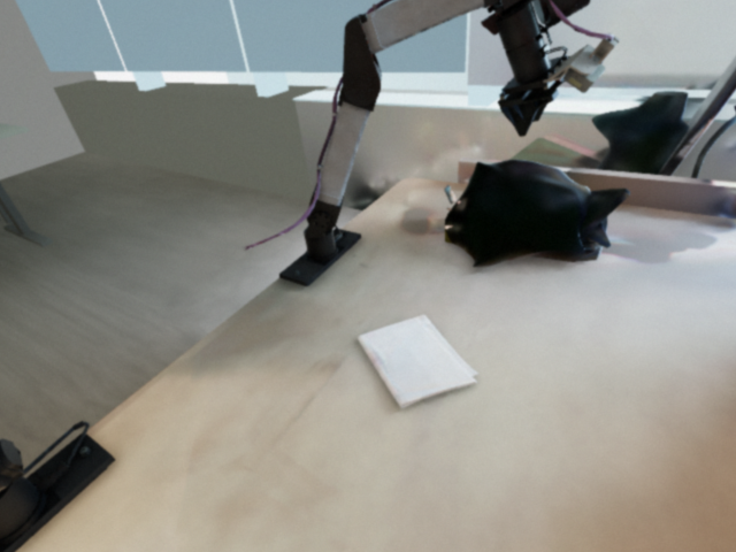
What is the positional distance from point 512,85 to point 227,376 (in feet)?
2.219

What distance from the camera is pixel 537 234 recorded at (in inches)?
31.39

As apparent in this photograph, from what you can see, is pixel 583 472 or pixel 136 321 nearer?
pixel 583 472

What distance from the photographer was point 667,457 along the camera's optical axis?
48.3 centimetres

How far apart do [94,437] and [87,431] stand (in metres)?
0.019

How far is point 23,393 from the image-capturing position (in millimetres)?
1656

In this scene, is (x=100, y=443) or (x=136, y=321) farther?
(x=136, y=321)

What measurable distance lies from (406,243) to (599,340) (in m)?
0.435

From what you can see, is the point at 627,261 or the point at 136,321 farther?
the point at 136,321

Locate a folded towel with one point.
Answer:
(398, 347)

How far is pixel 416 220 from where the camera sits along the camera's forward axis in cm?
100.6

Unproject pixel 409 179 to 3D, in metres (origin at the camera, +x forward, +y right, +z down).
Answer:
(1.215, 0.127, -0.294)

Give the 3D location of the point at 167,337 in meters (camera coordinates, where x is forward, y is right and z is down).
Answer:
(1.854, -0.928, 0.283)

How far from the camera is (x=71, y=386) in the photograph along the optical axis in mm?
1662

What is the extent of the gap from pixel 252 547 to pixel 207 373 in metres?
0.287

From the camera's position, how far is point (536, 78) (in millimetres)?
640

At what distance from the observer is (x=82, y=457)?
53.4 cm

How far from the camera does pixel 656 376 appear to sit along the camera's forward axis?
0.574 meters
